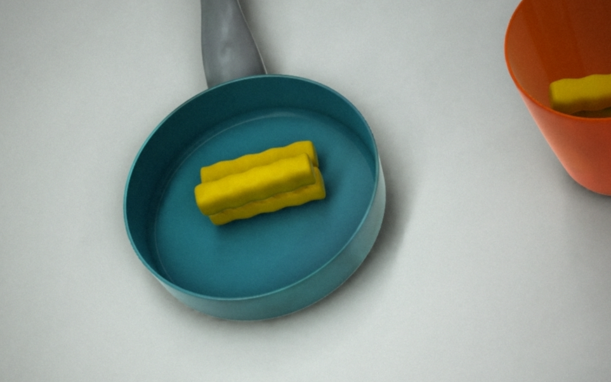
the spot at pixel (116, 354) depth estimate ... 67.7 centimetres
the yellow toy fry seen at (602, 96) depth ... 62.3 centimetres
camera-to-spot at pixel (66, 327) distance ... 69.1 centimetres
